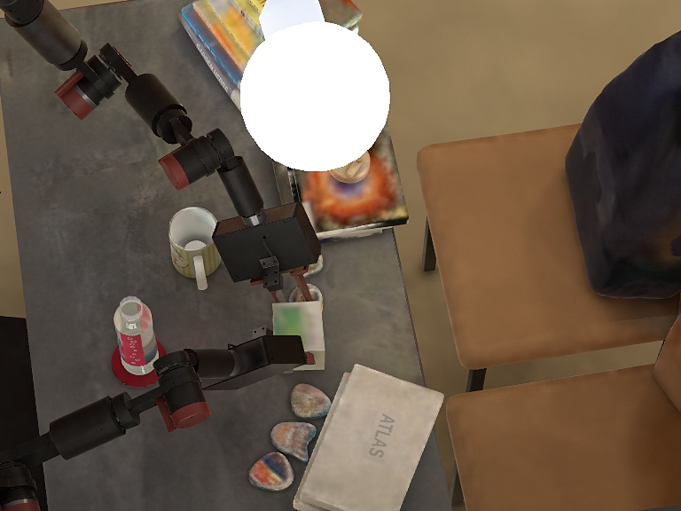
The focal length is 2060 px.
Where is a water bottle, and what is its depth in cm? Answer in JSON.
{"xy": [138, 359], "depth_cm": 313.9}
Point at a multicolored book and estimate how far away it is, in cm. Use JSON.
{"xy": [232, 68], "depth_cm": 340.8}
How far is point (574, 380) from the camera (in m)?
3.534
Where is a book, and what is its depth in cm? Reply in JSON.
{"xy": [199, 7], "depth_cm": 344.2}
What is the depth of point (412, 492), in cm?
311.4
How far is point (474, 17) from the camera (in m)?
4.405
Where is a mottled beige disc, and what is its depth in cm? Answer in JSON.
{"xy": [316, 404], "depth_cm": 317.2}
